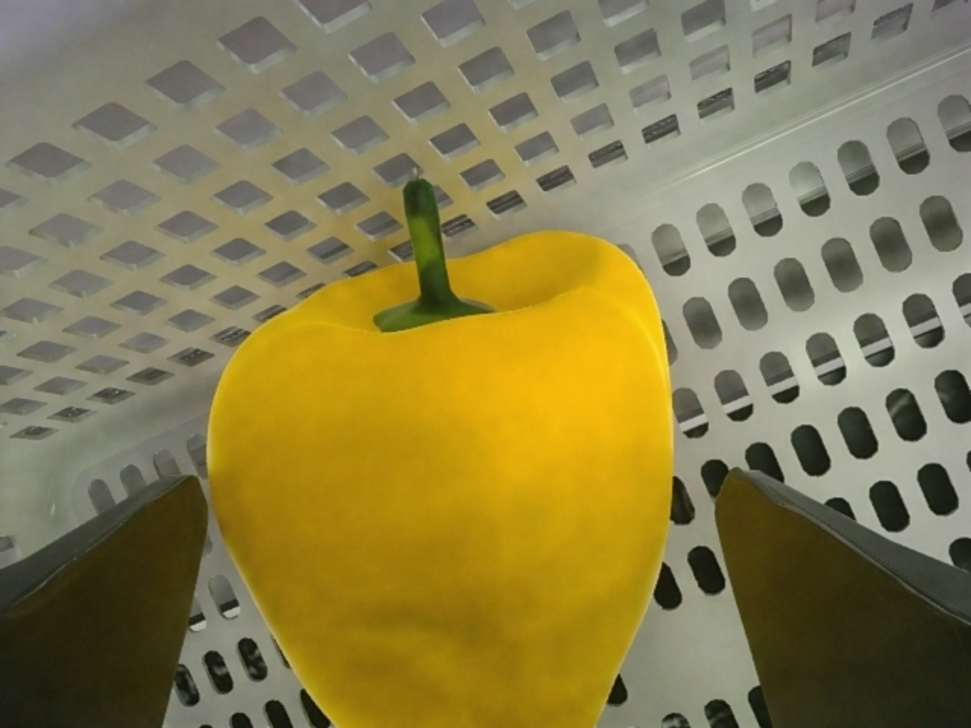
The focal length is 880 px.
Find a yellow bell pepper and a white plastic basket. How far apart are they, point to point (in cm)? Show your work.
Yellow bell pepper: at (402, 408), depth ≈ 11.2 cm
White plastic basket: at (49, 58), depth ≈ 9.3 cm
Offset across the image ≈ 5.2 cm
Depth offset = 11.2 - 9.3 = 1.9 cm
Distance = √(offset across the image² + depth offset²) = √(5.2² + 1.9²) = 5.5 cm
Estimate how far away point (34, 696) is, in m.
0.09
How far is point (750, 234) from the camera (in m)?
0.17
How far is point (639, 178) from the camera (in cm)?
17.4
